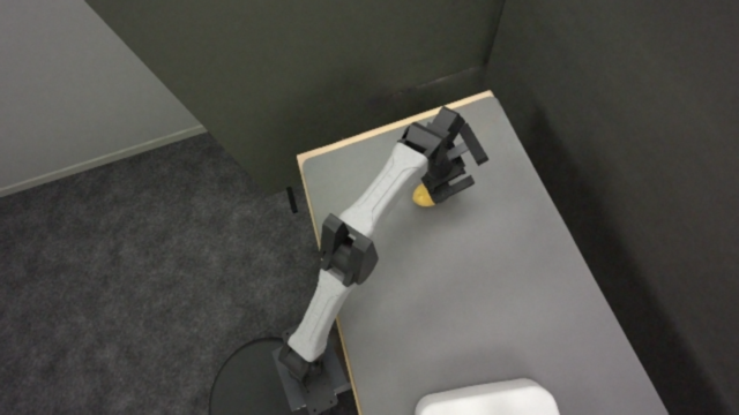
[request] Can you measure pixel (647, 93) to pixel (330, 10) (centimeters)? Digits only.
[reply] 84.2
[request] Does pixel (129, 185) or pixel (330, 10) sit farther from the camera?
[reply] pixel (129, 185)
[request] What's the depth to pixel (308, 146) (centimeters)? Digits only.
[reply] 168.3
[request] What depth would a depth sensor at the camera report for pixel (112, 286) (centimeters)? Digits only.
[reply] 188.8
